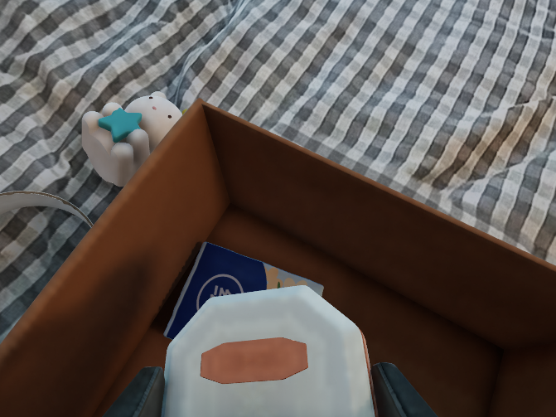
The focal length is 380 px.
Of pixel (244, 372) and pixel (510, 340), the camera is farther from pixel (510, 340).
The depth of pixel (444, 191) is 26.5 cm.
A string stretched from pixel (244, 372) to pixel (510, 340) would measure 17.7 cm.
The front-to-back separation from pixel (317, 360) back to pixel (50, 313) is 4.8 cm.
Seen from the camera, pixel (533, 160) lies at a depth of 27.7 cm.
